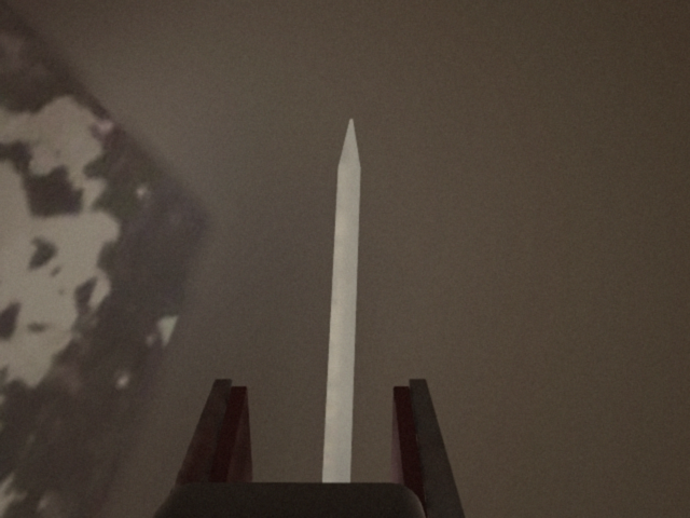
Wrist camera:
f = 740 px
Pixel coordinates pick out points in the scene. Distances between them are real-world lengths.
How far is it from the point at column 411, row 502 over to the point at column 190, row 505? -> 0.7 inches
The point at column 417, row 436 or the point at column 411, row 502: which one is nearer the camera? -> the point at column 411, row 502
How distant is the point at column 207, row 407 from the point at column 330, row 435? -> 1.4 inches
